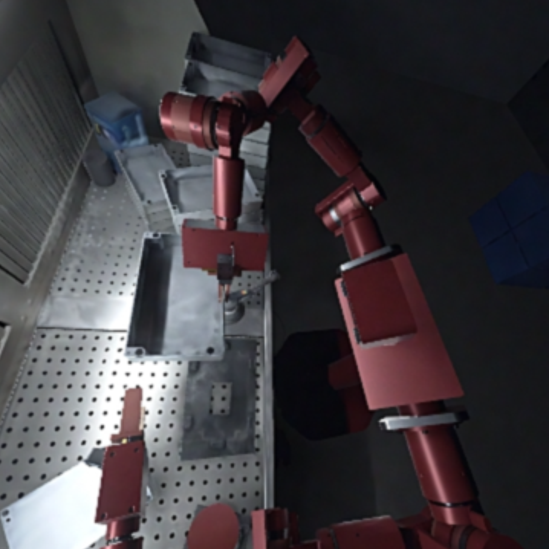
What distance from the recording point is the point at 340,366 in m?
1.145

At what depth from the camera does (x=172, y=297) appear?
1.733 ft

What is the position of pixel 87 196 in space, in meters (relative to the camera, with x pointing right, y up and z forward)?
(-0.692, 0.275, 1.038)

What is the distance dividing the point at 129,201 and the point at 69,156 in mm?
208

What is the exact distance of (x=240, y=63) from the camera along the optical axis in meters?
0.960

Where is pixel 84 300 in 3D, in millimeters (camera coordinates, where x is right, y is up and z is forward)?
(-593, -93, 843)

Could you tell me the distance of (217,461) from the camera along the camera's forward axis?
693mm

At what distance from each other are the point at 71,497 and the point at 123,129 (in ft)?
3.473

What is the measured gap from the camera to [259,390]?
2.660 feet

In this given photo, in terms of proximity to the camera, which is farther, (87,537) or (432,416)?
(87,537)

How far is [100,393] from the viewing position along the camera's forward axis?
721 mm

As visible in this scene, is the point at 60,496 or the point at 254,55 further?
the point at 254,55

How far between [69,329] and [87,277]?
0.566 ft

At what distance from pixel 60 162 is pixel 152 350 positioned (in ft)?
2.570

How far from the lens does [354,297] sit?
35.7 centimetres

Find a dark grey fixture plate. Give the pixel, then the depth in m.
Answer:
(204, 444), 0.702 m

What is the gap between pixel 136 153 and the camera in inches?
39.05

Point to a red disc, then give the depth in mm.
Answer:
[210, 534], 598 mm

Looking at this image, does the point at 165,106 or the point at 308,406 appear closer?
the point at 165,106

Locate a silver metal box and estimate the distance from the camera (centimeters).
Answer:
(196, 321), 51.3 centimeters
